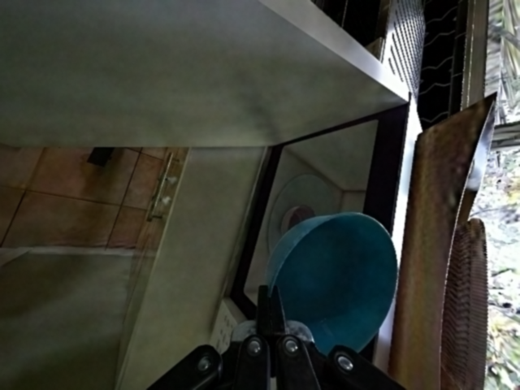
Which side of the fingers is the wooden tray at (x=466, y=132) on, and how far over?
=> right: 242 mm
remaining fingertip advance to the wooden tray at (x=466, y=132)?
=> 88 mm
